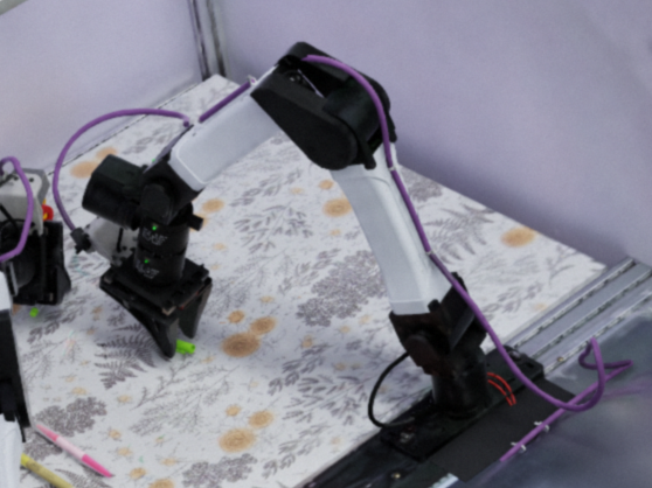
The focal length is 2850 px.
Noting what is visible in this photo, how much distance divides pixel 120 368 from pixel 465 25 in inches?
22.59

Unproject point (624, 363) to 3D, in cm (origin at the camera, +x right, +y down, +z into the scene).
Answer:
(33.1, 13.3, 316.3)

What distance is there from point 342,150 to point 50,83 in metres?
0.798

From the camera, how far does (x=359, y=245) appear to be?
3439 millimetres

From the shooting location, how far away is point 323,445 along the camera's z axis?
10.319 ft

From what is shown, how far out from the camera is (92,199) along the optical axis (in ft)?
10.480

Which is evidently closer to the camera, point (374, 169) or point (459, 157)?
point (374, 169)

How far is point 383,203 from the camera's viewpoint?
3.003 metres

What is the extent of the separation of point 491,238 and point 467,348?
0.328m

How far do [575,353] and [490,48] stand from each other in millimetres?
387

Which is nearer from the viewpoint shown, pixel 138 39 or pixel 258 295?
pixel 258 295

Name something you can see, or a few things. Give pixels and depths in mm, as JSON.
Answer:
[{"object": "yellow pen", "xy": [59, 485], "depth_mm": 3134}]

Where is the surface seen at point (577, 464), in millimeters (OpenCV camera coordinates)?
(270, 236, 3057)

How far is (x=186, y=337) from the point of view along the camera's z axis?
3.336 m

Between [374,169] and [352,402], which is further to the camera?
[352,402]

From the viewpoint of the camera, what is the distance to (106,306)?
11.176ft

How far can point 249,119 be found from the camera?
301.6 cm

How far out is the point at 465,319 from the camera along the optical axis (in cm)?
309.9
